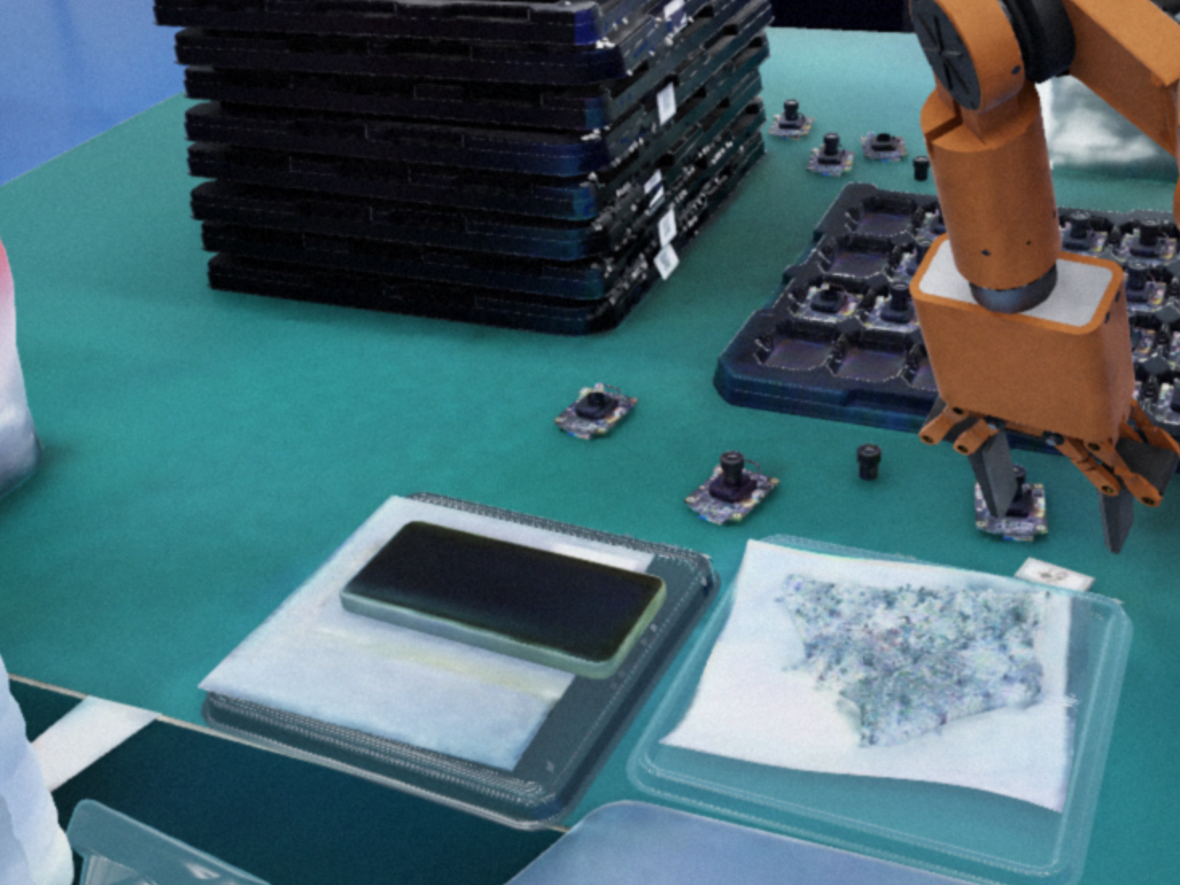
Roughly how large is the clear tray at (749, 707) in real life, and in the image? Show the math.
Physical size ≈ 20.5 cm
Edge pixels: (690, 650), (1107, 755)
Apparent size = √((1107 - 690)² + (755 - 650)²) = 430 px
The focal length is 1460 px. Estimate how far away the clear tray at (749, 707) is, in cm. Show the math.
Distance from the camera = focal length × physical size / apparent size = 1460 × 20.5 / 430 = 69.6 cm
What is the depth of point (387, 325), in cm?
112.1
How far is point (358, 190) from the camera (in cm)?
110.4
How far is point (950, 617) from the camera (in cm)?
75.7
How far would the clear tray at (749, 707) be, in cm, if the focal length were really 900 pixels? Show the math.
Distance from the camera = focal length × physical size / apparent size = 900 × 20.5 / 430 = 42.9 cm
